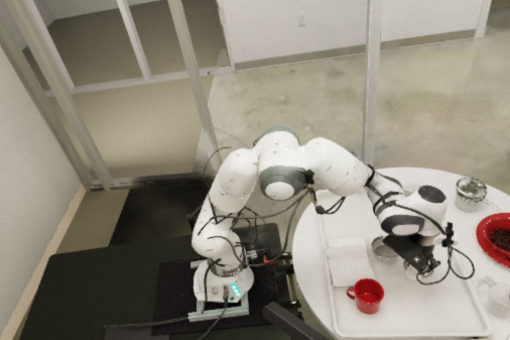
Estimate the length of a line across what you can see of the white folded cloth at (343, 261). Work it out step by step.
Physical size ≈ 14.7 cm
Endpoints: (329, 265), (368, 256)
Size in the image = √((368 - 329)² + (265 - 256)²) = 40 px
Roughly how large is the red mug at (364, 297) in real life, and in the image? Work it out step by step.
Physical size ≈ 10.6 cm
Endpoints: (355, 305), (381, 285)
Size in the image = √((381 - 355)² + (305 - 285)²) = 33 px
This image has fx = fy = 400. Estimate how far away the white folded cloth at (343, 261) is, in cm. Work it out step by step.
Distance = focal length · physical size / size in the image = 400 · 14.7 / 40 = 147.0 cm
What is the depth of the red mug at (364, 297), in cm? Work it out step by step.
Distance = focal length · physical size / size in the image = 400 · 10.6 / 33 = 128.5 cm
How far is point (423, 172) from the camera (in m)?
1.714
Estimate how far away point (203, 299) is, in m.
1.403
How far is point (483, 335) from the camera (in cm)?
115.3
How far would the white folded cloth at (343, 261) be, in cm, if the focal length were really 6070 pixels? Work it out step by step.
Distance = focal length · physical size / size in the image = 6070 · 14.7 / 40 = 2230.7 cm
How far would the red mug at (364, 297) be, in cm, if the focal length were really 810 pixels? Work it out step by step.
Distance = focal length · physical size / size in the image = 810 · 10.6 / 33 = 260.2 cm
